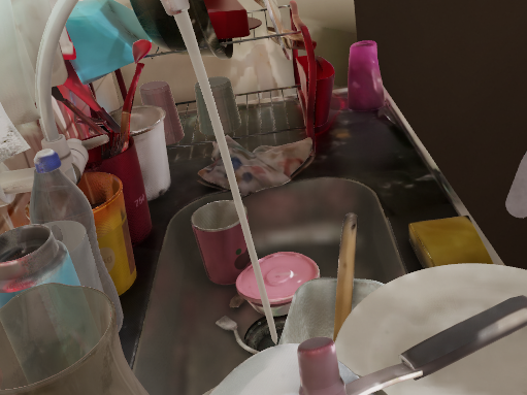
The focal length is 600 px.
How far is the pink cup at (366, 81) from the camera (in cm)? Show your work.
True span ~ 13.7 cm
Edge pixels: (366, 40), (366, 111)
Span in pixels = 111 - 40 = 71 px
Distance from the camera = focal length * true span / span in pixels = 600 * 13.7 / 71 = 115.8 cm
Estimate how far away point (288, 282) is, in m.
0.825
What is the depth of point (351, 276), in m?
0.681
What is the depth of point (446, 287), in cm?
60.7
